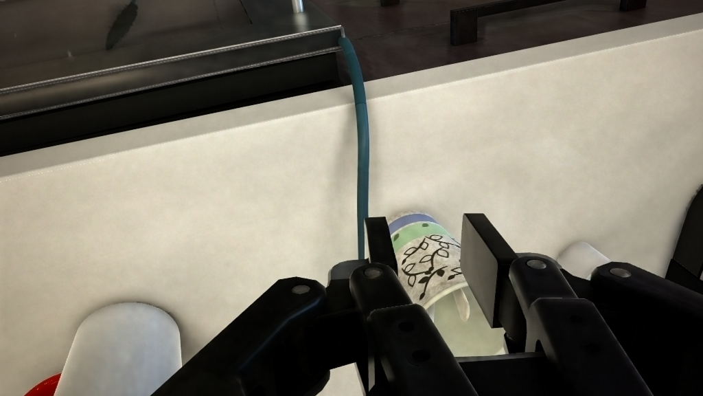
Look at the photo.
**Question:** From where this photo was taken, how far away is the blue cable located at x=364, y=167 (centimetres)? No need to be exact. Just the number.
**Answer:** 35

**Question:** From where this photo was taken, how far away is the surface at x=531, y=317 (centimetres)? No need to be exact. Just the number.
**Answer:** 11

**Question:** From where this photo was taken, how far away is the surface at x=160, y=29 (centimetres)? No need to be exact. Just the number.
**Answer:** 47

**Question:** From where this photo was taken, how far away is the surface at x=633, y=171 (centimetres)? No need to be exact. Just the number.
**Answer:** 47

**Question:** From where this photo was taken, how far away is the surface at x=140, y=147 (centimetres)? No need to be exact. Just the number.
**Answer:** 34

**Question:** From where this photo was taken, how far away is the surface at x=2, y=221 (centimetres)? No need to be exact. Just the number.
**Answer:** 33

